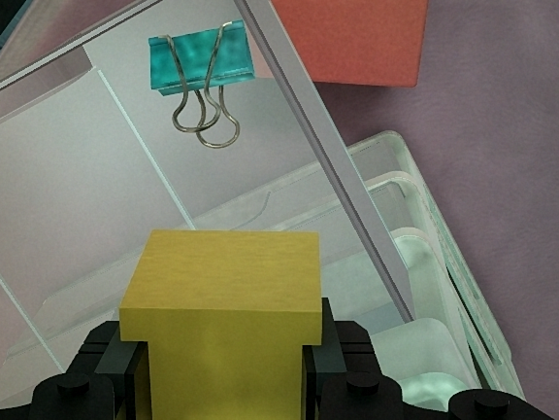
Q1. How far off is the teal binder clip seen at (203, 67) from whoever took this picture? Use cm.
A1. 26 centimeters

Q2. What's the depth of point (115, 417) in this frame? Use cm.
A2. 13 centimeters

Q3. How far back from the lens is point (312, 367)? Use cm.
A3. 14 centimeters

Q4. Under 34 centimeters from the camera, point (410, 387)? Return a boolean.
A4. true

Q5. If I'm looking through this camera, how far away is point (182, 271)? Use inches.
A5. 6 inches

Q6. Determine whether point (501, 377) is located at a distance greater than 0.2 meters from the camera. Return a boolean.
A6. true

